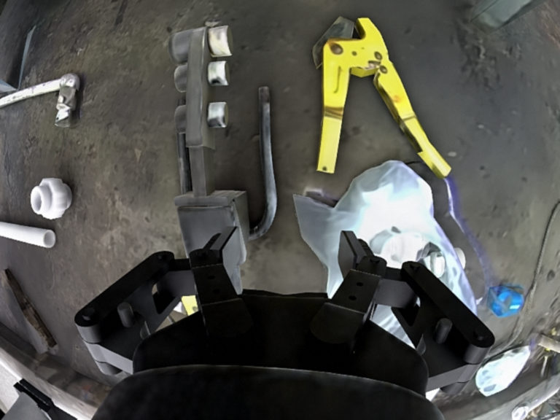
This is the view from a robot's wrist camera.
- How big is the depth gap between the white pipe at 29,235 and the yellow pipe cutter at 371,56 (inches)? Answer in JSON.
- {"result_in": 2.1}
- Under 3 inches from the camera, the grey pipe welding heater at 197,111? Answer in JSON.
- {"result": false}
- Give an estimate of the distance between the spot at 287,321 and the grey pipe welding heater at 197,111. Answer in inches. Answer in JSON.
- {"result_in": 6.6}
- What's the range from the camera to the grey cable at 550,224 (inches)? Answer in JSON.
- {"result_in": 11.0}
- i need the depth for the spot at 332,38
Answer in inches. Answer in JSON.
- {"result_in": 10.0}
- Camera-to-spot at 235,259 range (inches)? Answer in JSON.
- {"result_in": 5.8}
